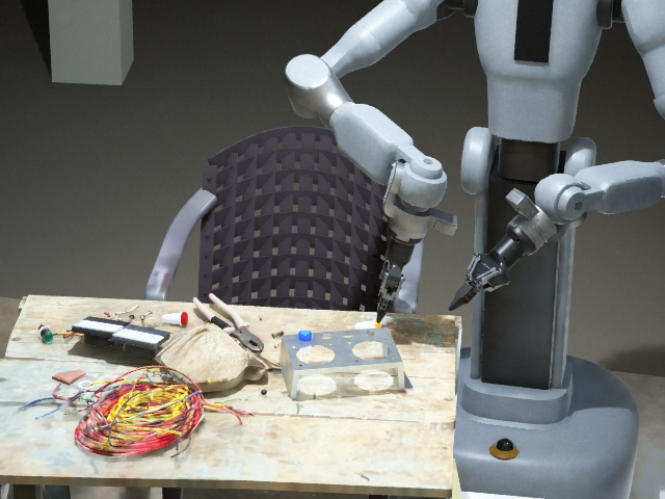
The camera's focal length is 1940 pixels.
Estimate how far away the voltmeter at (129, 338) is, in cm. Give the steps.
Physical size ≈ 9.2 cm
Opposite edges: (112, 335), (159, 345)
Size in pixels = √((159 - 112)² + (345 - 335)²) = 48 px
Depth = focal length · physical size / size in pixels = 1940 · 9.2 / 48 = 371.8 cm
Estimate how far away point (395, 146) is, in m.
3.665
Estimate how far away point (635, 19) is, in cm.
384.7
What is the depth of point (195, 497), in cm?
457.2
